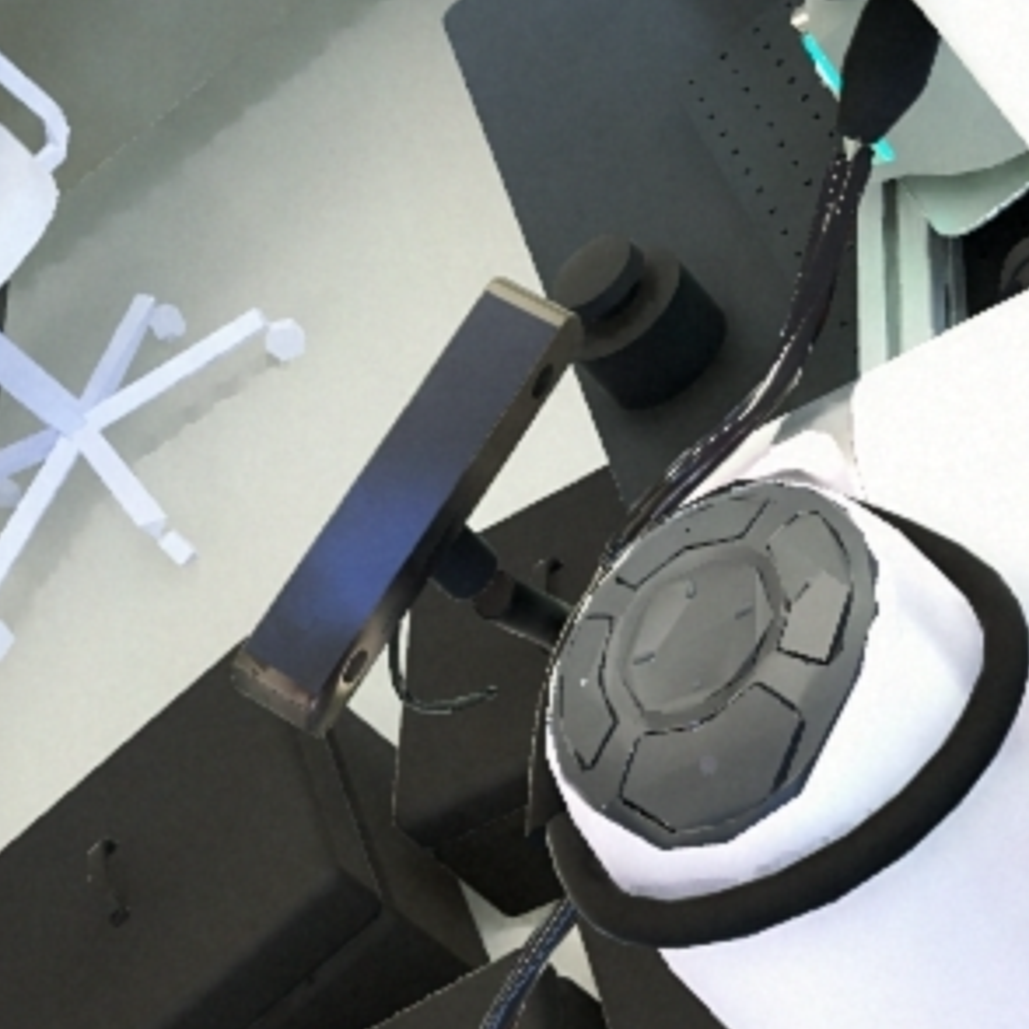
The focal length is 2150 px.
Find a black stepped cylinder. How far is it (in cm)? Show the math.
Location: (673, 337)
Edge pixels: (572, 255), (696, 379)
Size in pixels = sqrt((696 - 572)**2 + (379 - 255)**2) = 175 px
True size ~ 9.5 cm
Distance = focal length * true size / size in pixels = 2150 * 9.5 / 175 = 116.7 cm
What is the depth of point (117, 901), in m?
1.974
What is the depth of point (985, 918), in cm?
36.0
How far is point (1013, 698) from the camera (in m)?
0.360
